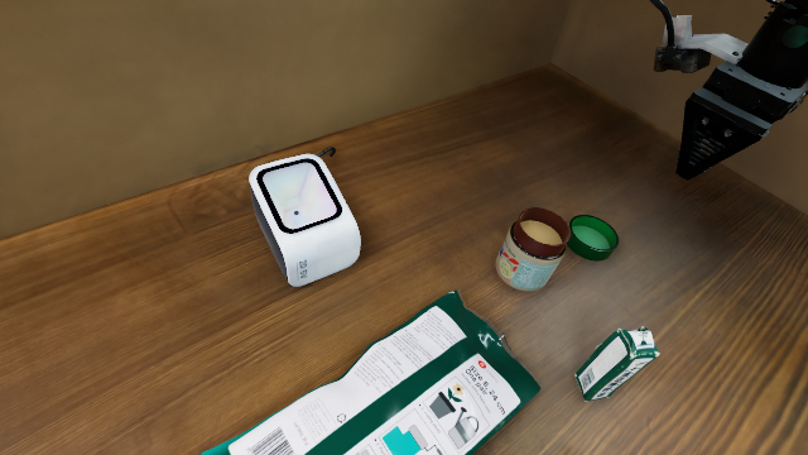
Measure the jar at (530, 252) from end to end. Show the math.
True size ≈ 10.0 cm
Edges: (513, 288), (551, 211)
Size in the image = √((551 - 513)² + (288 - 211)²) = 86 px
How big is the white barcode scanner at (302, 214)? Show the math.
True size ≈ 14.0 cm
Edges: (276, 161), (332, 274)
Size in the image = √((332 - 276)² + (274 - 161)²) = 126 px
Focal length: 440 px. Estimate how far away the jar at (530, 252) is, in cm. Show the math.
Distance = focal length × true size / size in the image = 440 × 10.0 / 86 = 51.2 cm
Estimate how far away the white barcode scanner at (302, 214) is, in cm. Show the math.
Distance = focal length × true size / size in the image = 440 × 14.0 / 126 = 48.9 cm
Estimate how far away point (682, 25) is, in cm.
42.0
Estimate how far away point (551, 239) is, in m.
0.500
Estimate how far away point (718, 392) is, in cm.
46.6
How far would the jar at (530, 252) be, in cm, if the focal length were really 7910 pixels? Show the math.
Distance = focal length × true size / size in the image = 7910 × 10.0 / 86 = 919.8 cm
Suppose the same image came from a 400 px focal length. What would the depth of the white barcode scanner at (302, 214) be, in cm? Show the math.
Distance = focal length × true size / size in the image = 400 × 14.0 / 126 = 44.4 cm
